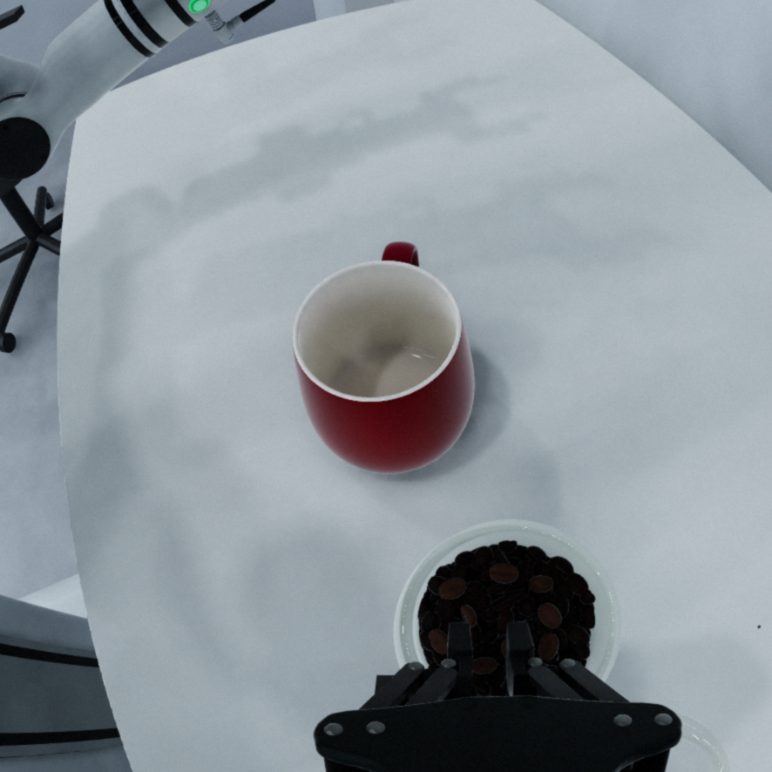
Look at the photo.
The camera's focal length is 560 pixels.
Along the viewing direction, how far away is the red cup at (x=354, y=335) (cm)?
32.2
How big is the sideways gap from the hand to the red cup at (x=354, y=335), and which way (cm)?
7.2 to the left
wrist camera vertical offset from the gripper's centerline to the red cup at (x=354, y=335)
Give it in cm.
11.0 up
